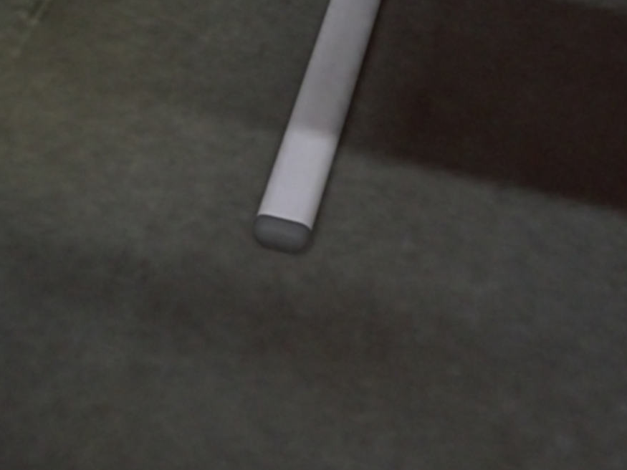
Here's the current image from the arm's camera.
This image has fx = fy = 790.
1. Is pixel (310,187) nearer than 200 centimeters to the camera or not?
Yes.
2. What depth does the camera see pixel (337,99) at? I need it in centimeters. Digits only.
92.6
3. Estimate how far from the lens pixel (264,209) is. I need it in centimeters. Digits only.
86.3
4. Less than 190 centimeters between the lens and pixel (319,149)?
Yes.
